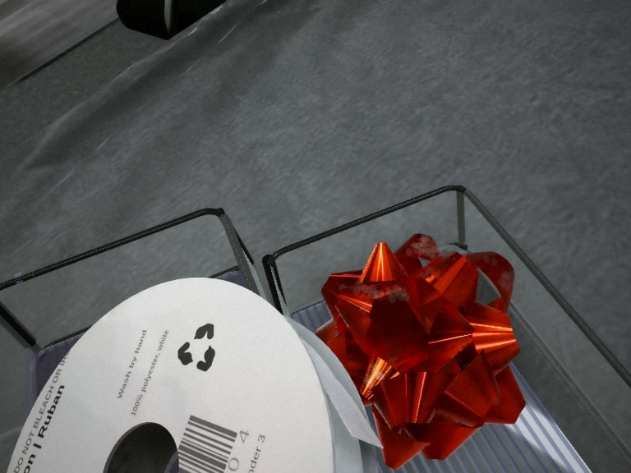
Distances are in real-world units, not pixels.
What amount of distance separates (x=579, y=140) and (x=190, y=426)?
8.20 inches

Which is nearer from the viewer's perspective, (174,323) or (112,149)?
(174,323)

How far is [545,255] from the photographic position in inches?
8.02

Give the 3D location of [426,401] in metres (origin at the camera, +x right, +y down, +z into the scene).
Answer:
(0.029, 0.044, 0.142)

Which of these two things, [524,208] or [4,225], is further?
[4,225]

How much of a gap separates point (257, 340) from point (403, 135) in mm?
177

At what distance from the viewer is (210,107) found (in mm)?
297

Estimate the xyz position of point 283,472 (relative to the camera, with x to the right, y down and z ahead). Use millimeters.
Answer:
(-5, 39, 87)

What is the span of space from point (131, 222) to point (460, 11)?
220 millimetres

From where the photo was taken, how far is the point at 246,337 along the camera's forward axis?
10.3cm

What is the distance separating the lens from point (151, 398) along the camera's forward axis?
0.106 meters

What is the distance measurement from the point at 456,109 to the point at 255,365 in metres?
0.200

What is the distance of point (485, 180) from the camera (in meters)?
0.230

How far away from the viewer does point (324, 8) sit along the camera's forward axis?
34.5cm

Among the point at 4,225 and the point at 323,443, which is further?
the point at 4,225

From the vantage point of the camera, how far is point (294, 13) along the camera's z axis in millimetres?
346

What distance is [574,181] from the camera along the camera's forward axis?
0.221 m
